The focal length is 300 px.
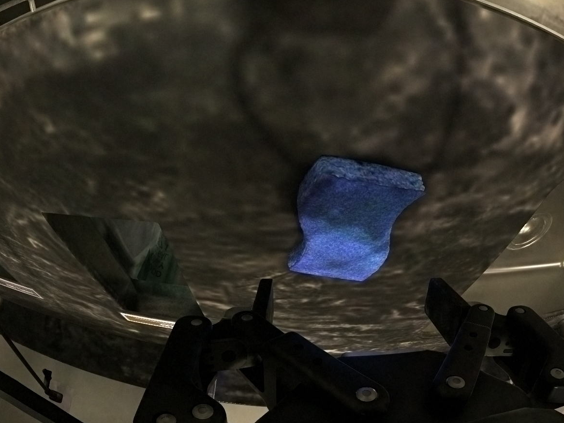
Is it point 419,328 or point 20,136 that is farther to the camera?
point 419,328

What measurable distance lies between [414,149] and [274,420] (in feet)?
0.531

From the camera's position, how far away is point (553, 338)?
0.238 ft

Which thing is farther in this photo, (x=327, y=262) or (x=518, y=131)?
(x=327, y=262)

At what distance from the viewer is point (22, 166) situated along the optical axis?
0.191 meters

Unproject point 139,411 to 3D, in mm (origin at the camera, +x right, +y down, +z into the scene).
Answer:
(-36, 51, 58)

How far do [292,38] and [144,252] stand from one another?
511mm

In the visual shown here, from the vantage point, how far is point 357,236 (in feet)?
0.658

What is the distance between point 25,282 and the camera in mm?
408

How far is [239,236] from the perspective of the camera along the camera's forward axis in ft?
0.794

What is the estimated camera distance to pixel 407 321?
1.253ft

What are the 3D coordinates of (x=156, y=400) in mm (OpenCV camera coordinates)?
(-33, 49, 63)

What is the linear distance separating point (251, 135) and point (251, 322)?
0.106 metres

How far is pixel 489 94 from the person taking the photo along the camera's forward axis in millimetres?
133

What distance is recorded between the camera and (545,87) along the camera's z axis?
12.1cm

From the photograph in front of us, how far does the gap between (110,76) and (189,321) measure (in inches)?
5.42

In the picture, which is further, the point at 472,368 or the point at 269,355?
the point at 269,355
